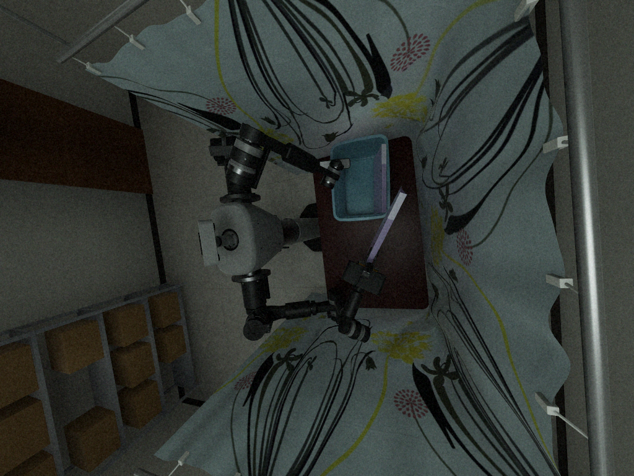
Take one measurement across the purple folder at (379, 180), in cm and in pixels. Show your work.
Actual size ≈ 32.0 cm
Edge pixels: (379, 148), (379, 213)
Size in the image = 213 - 148 = 65 px
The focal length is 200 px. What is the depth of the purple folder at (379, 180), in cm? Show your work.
Distance from the camera = focal length * actual size / size in the image = 200 * 32.0 / 65 = 98.5 cm
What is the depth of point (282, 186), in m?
2.211
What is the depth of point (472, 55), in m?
0.376
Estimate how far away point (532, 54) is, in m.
0.243
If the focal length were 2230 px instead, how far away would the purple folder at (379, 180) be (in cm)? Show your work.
Distance from the camera = focal length * actual size / size in the image = 2230 * 32.0 / 65 = 1097.8 cm
